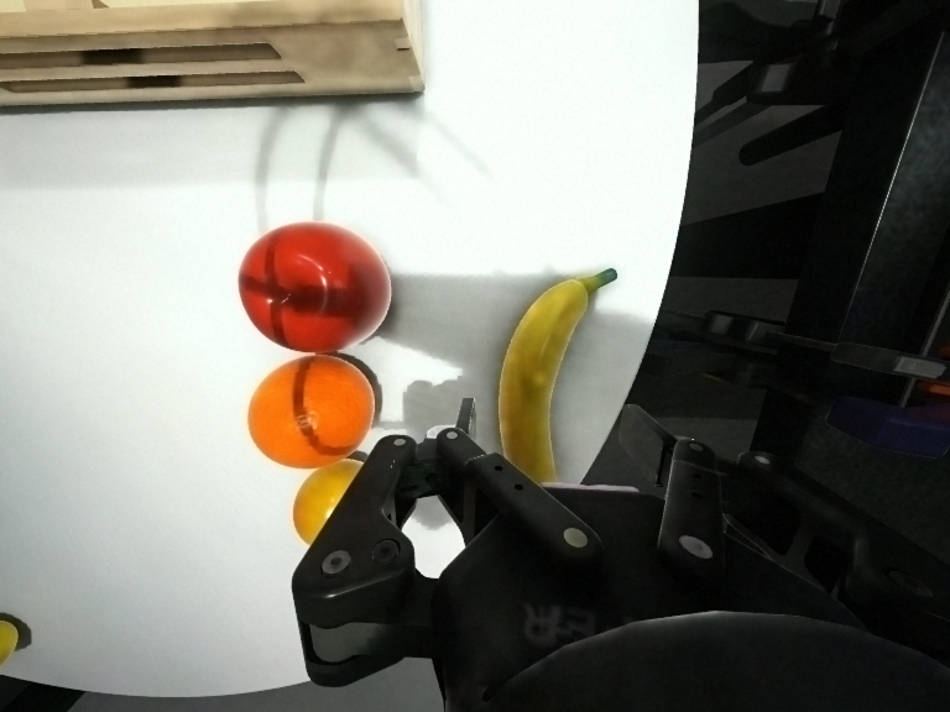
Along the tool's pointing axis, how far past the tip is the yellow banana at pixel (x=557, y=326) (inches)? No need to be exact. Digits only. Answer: 1
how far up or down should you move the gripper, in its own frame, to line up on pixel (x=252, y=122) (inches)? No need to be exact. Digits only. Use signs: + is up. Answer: +6
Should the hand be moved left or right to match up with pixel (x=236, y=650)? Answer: left
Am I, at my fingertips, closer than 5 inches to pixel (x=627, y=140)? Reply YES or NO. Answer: NO
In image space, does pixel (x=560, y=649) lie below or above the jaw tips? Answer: below
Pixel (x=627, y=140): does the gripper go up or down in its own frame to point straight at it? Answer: up
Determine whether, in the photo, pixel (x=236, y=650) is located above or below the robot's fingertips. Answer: below
